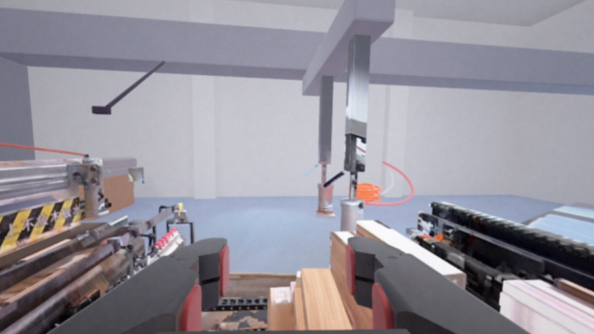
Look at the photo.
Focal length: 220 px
1. Of the red-orange hose at (13, 146) and the light wooden plank at (319, 290), which is a longer way from the camera?
The red-orange hose
2. Guess how far the machine at (63, 248) is from the lens.
24.3 inches
3. Out of pixel (183, 285) and pixel (334, 258), which is closer in?
Pixel (183, 285)
4. What's the depth of pixel (447, 289) in this frame?
4.0 inches
5. Depth of pixel (391, 284) from the viewer?
4.2 inches
6. Relative to the camera, is pixel (550, 311) farther off than pixel (207, 254)? Return a boolean.
True
7. At what distance from the camera does pixel (447, 323) appear?
3.0 inches
